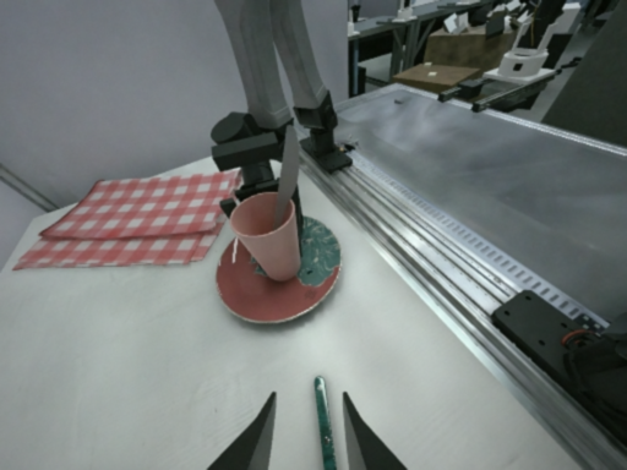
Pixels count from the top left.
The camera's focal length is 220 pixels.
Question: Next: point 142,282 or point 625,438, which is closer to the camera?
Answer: point 625,438

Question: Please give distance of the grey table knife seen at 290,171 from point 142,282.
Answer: 364 mm

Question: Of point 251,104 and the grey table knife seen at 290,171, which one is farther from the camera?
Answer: point 251,104

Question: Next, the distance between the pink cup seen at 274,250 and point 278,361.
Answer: 149 mm

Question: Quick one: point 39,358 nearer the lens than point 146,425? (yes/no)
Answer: no

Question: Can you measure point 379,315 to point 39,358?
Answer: 524 mm

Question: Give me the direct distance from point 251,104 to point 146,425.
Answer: 477 mm

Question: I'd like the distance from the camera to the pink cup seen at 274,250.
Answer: 287 mm

